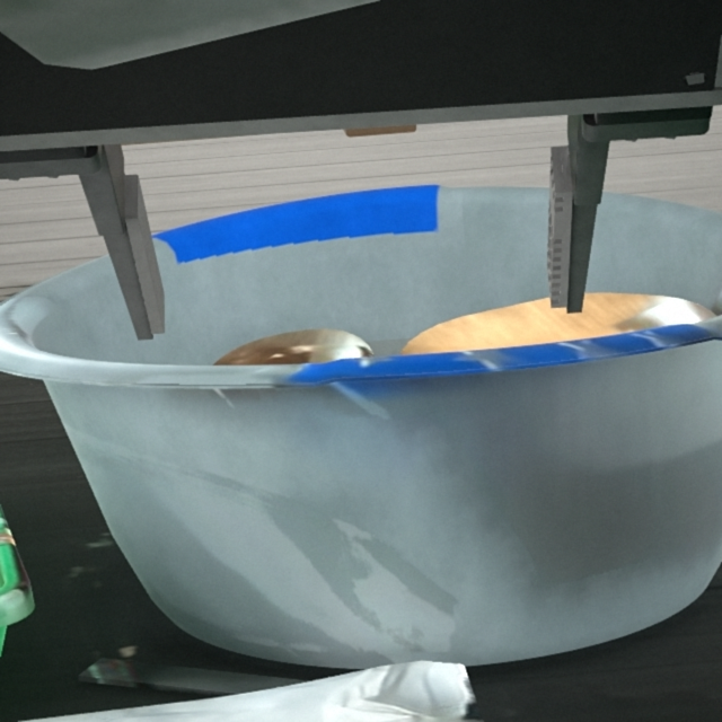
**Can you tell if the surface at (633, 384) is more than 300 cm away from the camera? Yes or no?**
No

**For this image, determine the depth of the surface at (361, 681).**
Roughly 109.3 cm

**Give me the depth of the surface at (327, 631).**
Roughly 111.2 cm

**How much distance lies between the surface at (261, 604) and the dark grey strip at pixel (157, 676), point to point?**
Roughly 5.7 cm

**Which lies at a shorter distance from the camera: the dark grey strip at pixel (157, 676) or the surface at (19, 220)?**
The dark grey strip at pixel (157, 676)

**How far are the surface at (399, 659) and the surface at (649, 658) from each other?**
Roughly 10.5 cm

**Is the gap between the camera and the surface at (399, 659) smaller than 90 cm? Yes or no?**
No

